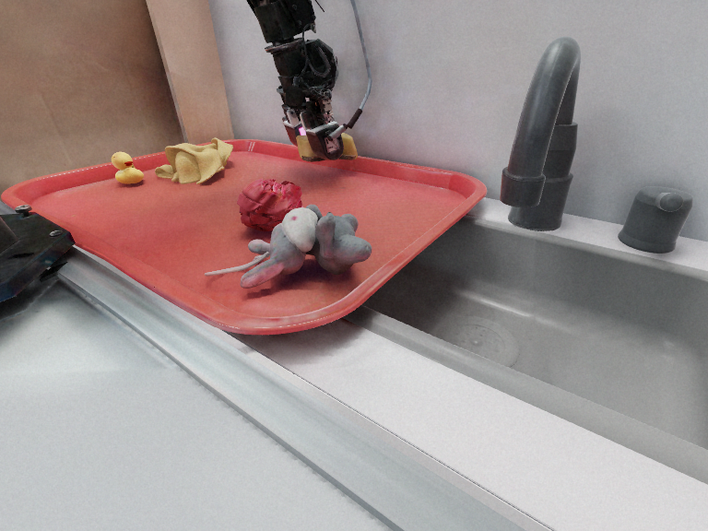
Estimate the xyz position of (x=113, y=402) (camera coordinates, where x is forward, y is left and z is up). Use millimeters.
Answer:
(150, 95, -55)

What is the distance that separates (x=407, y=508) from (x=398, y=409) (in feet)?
0.165

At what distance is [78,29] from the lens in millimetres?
432

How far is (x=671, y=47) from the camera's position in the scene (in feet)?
0.811

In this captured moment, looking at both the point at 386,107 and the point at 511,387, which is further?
the point at 386,107

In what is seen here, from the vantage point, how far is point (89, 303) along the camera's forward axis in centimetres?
21.0

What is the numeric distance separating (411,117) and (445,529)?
37.9 centimetres

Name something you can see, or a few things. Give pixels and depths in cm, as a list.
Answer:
- grey plush toy [301,224]: 21.7 cm
- crumpled red ball [262,206]: 27.9 cm
- yellow cloth [204,158]: 42.0 cm
- tap knob [648,219]: 25.6 cm

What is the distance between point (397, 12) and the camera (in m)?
0.356

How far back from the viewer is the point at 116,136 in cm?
49.3

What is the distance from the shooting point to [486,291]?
32.3 centimetres

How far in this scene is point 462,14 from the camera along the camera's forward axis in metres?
0.321

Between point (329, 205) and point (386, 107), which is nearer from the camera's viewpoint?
point (329, 205)

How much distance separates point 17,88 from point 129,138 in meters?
0.114

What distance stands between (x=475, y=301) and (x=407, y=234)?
0.301 feet

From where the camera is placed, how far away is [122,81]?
0.479m

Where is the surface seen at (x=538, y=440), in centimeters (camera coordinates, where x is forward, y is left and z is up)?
(13.9, -7.4, -6.9)

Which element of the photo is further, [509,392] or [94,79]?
[94,79]
